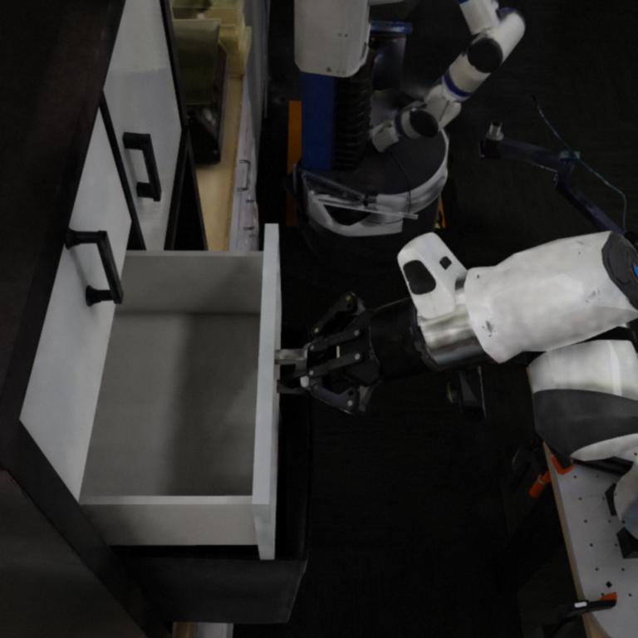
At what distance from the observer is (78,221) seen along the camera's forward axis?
2.022 feet

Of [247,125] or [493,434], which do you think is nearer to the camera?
[247,125]

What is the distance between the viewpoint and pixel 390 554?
2012 millimetres

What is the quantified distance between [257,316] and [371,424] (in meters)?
1.386

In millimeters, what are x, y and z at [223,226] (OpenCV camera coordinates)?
(-208, -201, 1556)

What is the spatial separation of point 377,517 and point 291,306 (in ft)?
2.619

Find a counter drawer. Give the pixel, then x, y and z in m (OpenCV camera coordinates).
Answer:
(242, 220), at (-0.199, -0.258, 1.878)

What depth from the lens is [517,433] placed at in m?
2.234

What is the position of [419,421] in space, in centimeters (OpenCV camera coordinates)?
(31.4, 32.2, 225.1)

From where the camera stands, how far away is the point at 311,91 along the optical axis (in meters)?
2.063

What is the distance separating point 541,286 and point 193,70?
1219 mm

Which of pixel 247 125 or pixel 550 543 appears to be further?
pixel 247 125

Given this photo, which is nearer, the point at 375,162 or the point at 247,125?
the point at 247,125

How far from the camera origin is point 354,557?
200.7 cm

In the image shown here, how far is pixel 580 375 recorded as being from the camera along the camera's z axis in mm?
623

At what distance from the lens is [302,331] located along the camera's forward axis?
99.7 cm

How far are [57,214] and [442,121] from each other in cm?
175.1

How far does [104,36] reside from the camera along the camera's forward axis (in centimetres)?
67.6
